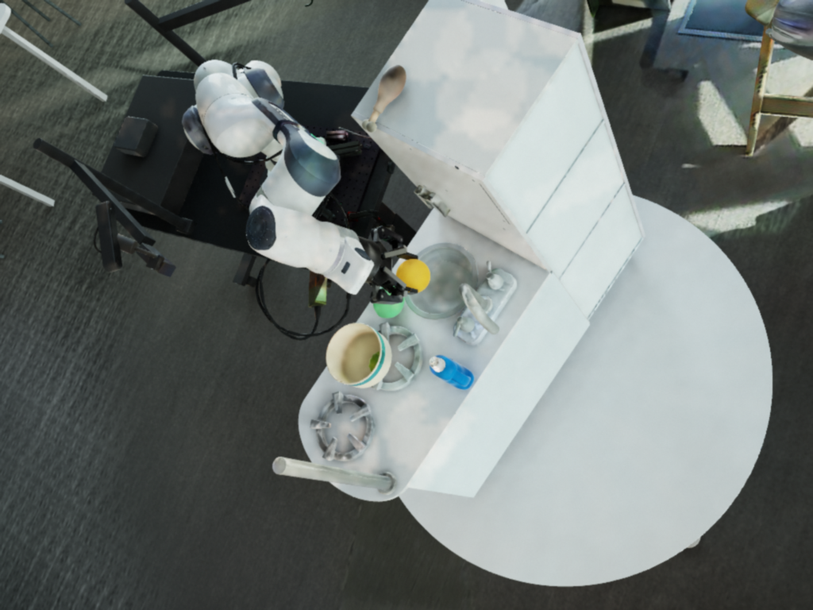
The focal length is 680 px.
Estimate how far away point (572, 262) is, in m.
1.381
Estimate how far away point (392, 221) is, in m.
2.347
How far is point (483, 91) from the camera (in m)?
1.024
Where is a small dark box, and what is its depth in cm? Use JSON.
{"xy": [143, 131], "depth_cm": 232.1}
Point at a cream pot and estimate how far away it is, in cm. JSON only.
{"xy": [349, 346], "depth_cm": 140.4}
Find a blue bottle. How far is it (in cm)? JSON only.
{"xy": [463, 380], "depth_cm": 123.4}
